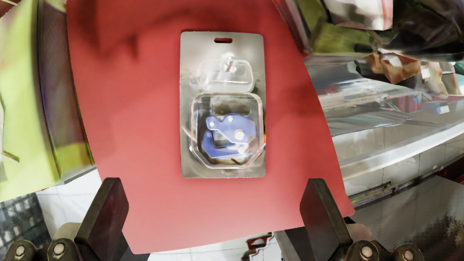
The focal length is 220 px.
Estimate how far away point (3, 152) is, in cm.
14.6
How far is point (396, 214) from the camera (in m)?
0.891
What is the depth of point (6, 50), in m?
0.130
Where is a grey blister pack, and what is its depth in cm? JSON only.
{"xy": [217, 81], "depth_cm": 16.6}
